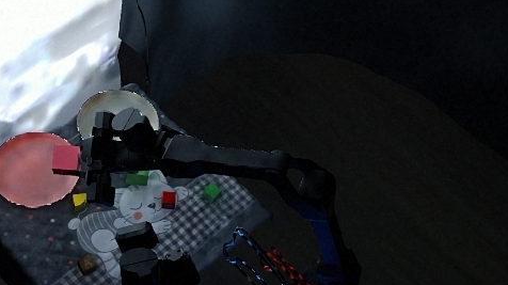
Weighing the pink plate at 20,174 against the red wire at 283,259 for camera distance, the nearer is the red wire.
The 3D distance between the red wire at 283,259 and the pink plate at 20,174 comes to 67.3 centimeters.
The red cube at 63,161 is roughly 5.4 centimeters across.
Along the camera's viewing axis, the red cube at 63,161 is 118.3 centimeters out.
